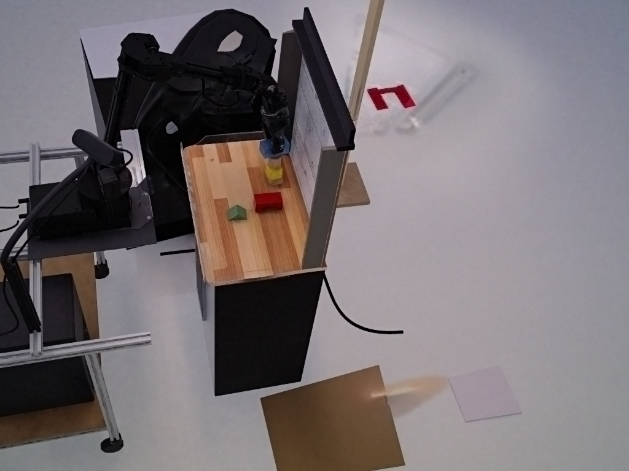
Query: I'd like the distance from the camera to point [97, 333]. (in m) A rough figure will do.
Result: 1.7 m
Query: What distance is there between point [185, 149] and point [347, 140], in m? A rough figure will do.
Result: 0.6 m
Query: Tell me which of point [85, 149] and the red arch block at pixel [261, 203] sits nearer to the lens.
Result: Point [85, 149]
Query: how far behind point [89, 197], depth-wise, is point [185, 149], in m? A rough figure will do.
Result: 0.3 m
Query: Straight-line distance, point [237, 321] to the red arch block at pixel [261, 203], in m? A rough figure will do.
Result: 0.3 m
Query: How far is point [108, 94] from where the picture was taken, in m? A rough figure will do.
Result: 1.8 m
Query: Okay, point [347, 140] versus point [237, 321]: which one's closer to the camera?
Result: Point [347, 140]
